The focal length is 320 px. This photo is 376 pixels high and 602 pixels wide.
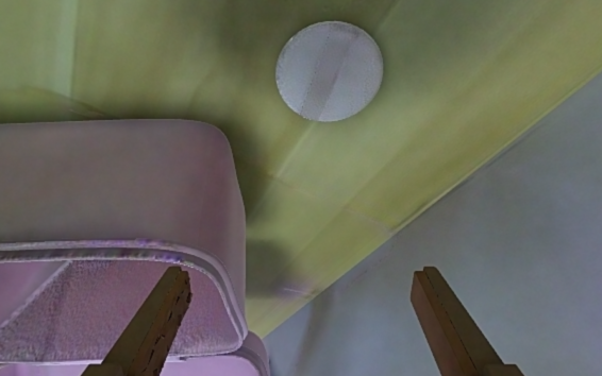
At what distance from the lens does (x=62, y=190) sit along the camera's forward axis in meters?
0.145

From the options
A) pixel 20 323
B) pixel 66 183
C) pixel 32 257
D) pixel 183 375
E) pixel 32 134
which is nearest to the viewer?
pixel 32 257

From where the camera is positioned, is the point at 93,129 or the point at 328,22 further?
the point at 93,129

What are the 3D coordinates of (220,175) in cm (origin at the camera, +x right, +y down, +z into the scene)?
(-4.4, -0.9, 16.9)

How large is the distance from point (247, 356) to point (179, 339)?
0.045 meters

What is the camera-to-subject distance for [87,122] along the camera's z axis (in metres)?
0.182

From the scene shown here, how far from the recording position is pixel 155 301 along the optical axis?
0.304ft

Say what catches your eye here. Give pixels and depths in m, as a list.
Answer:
- round powder puff (320, 89): 0.165 m

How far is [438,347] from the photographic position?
8.8 centimetres

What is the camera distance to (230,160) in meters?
0.192

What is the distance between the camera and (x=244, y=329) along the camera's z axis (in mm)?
189

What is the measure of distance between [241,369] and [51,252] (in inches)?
6.88

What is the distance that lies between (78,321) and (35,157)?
4.70 inches

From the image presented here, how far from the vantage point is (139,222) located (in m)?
0.134

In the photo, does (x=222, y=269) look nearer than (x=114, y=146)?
Yes

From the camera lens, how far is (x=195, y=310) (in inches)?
8.82

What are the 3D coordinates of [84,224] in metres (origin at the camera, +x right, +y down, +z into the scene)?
(-0.090, 0.013, 0.132)

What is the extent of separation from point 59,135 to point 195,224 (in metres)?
0.107
